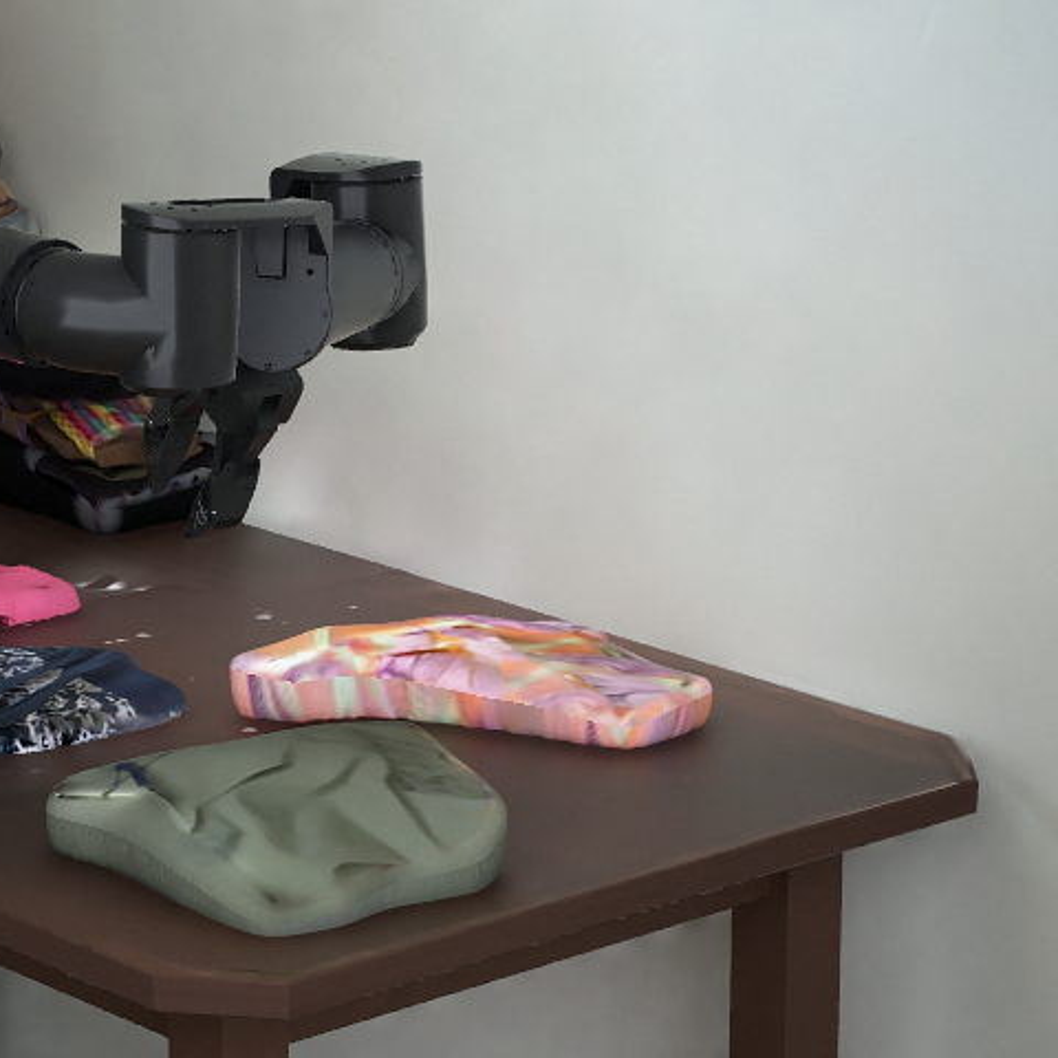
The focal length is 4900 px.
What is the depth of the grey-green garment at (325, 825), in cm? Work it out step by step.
Actual size ~ 28.9 cm
Edge pixels: (100, 866), (500, 795)
Size in the image = sqrt((500 - 100)**2 + (866 - 795)**2) = 406 px
Depth = focal length * actual size / size in the image = 4900 * 28.9 / 406 = 348.8 cm
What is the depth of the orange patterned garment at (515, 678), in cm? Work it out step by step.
Actual size ~ 37.2 cm
Edge pixels: (235, 656), (711, 694)
Size in the image = sqrt((711 - 235)**2 + (694 - 656)**2) = 478 px
Depth = focal length * actual size / size in the image = 4900 * 37.2 / 478 = 381.3 cm
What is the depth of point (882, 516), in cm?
383.2
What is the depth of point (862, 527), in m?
3.851
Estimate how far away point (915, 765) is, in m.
3.724
